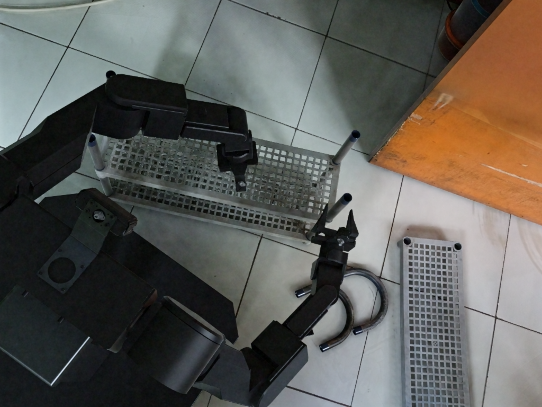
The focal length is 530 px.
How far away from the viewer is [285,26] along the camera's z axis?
1.930m

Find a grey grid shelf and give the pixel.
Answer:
(405, 370)

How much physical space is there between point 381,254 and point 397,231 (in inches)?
3.97

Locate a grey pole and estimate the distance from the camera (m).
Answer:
[340,202], 1.312 m

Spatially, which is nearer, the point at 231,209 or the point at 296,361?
the point at 296,361

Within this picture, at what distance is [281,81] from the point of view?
73.01 inches

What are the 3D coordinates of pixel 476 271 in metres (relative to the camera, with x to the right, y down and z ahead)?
(0.680, 0.225, 1.758)

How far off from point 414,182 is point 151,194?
0.883m

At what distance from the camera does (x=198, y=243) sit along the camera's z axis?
64.03 inches

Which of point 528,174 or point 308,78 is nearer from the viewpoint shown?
point 528,174

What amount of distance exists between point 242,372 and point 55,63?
1240 mm

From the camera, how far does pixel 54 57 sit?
173.6 cm

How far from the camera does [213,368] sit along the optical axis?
905mm

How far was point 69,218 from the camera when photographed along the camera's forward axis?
134.2 centimetres

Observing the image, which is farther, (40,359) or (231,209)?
(231,209)

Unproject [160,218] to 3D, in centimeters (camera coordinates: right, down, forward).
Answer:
(-34.0, 4.6, 163.1)

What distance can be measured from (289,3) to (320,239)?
1051mm

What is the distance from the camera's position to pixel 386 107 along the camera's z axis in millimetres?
1896

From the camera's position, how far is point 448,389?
1577 mm
